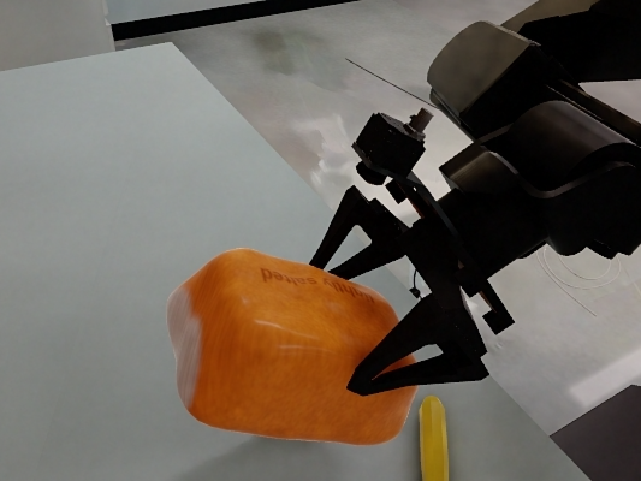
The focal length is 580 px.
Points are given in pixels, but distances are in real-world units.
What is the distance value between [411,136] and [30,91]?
28.74 inches

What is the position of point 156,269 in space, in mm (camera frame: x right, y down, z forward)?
(-162, 29, 570)

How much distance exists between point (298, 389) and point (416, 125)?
0.154 m

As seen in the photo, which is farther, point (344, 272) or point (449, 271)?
point (344, 272)

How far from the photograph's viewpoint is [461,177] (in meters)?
0.345

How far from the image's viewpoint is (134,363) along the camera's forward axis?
0.484 metres

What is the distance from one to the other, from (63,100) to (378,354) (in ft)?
2.256

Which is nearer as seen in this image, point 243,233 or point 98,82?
point 243,233

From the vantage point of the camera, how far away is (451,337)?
0.303 m

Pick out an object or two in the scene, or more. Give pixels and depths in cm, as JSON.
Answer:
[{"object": "orange packet", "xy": [280, 349], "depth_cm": 30.6}, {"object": "yellow handled screwdriver", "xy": [432, 413], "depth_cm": 44.6}]

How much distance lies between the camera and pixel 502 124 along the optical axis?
495 mm

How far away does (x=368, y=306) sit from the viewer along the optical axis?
38.3 centimetres

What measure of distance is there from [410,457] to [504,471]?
0.068 metres

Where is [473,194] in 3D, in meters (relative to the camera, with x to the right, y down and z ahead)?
(0.086, -0.026, 0.334)

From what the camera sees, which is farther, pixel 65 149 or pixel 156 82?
pixel 156 82

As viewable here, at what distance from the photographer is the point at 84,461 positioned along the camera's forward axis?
16.40 inches

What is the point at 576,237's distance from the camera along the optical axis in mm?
337

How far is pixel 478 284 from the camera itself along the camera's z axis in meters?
0.313
